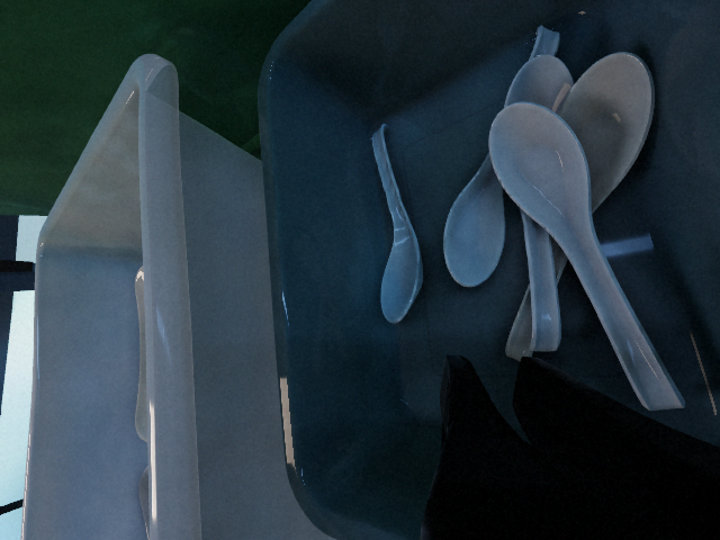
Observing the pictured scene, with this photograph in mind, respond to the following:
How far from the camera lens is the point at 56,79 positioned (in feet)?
0.87

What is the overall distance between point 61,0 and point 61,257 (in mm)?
346

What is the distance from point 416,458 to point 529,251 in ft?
0.45

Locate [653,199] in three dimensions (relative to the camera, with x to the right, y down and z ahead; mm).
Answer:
(148, -36, 155)

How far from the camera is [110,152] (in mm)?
276

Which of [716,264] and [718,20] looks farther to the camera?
[716,264]

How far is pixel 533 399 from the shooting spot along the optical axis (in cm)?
10.3

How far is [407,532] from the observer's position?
0.445ft

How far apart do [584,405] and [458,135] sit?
0.634 ft

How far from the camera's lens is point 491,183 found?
0.20 meters

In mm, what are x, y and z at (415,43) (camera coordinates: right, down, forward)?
(36, -148, 201)

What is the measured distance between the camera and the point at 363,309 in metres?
0.23

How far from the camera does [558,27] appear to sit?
0.19 metres

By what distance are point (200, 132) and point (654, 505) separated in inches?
11.49

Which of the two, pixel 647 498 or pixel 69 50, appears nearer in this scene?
pixel 647 498

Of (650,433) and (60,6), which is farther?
(60,6)

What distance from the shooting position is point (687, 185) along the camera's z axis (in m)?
0.13
